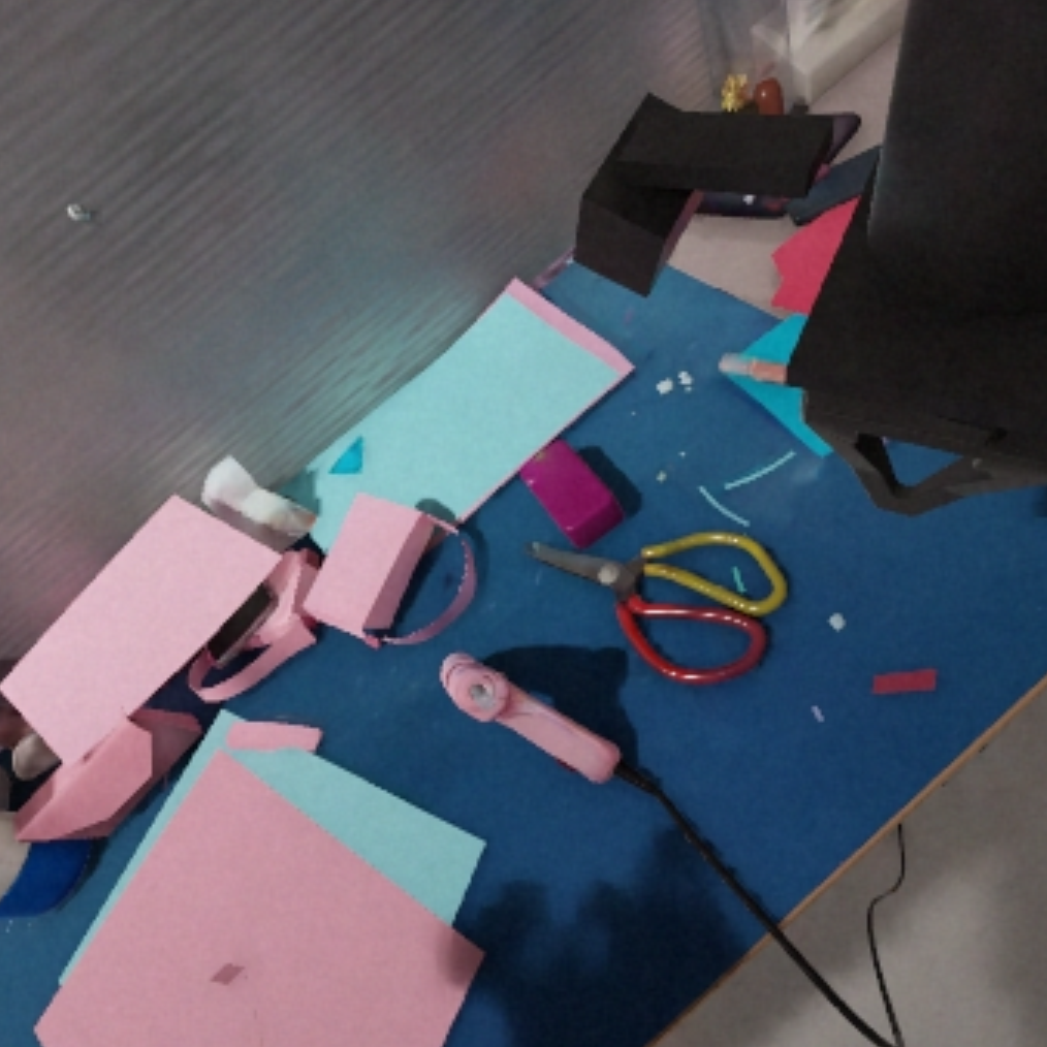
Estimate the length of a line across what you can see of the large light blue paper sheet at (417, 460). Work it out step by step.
True size ≈ 30.7 cm
Opposite edges: (319, 546), (563, 334)
Size in pixels = √((563 − 319)² + (546 − 334)²) = 323 px
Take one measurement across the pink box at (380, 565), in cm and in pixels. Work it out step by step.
True size ≈ 10.8 cm
Opposite edges: (347, 631), (409, 508)
Size in pixels = √((409 − 347)² + (631 − 508)²) = 138 px
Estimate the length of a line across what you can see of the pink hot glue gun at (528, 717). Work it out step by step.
True size ≈ 14.0 cm
Opposite edges: (443, 669), (656, 789)
Size in pixels = √((656 − 443)² + (789 − 669)²) = 244 px
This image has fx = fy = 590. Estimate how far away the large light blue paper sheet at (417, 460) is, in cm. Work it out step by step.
Distance from the camera = focal length × true size / size in pixels = 590 × 30.7 / 323 = 56.1 cm
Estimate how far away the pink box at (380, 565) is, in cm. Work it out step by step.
Distance from the camera = focal length × true size / size in pixels = 590 × 10.8 / 138 = 46.2 cm
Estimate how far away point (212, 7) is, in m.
0.400
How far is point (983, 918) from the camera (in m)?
0.825
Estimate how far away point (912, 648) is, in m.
0.326
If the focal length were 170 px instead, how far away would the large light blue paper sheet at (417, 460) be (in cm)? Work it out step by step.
Distance from the camera = focal length × true size / size in pixels = 170 × 30.7 / 323 = 16.2 cm
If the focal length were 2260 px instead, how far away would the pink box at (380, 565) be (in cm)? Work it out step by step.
Distance from the camera = focal length × true size / size in pixels = 2260 × 10.8 / 138 = 176.9 cm
